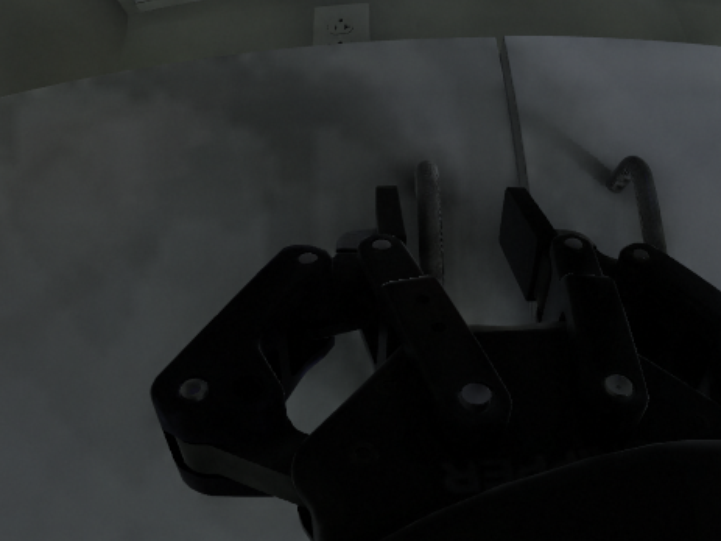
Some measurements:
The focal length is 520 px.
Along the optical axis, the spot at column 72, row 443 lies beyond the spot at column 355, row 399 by 100 millimetres.
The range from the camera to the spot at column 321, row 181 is 205 millimetres.
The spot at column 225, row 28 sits 639 millimetres from the camera.
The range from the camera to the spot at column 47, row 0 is 470 millimetres.
